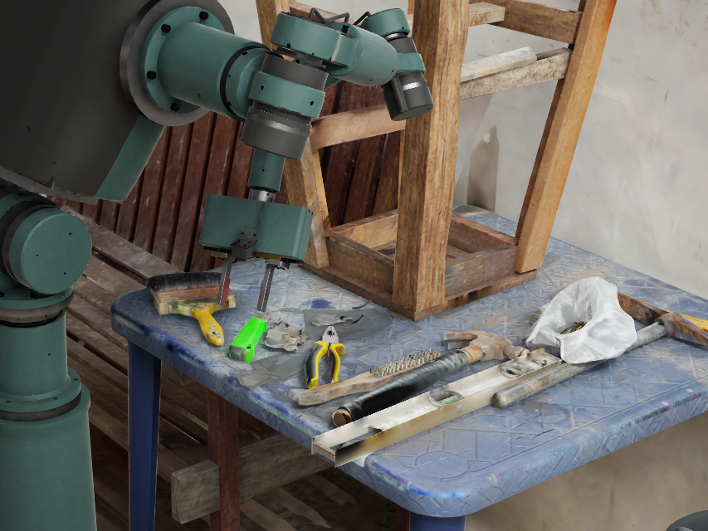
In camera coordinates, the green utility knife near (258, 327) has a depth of 2.46 m.
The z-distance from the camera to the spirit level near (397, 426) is 2.17 m.
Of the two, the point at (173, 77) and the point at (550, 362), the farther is the point at (550, 362).
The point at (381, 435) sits 2.15 m from the camera.
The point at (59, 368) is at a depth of 2.23 m.
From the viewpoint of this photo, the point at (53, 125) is 2.05 m away.
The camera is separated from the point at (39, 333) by 2.19 m.
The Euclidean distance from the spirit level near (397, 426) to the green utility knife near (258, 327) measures 0.37 m.
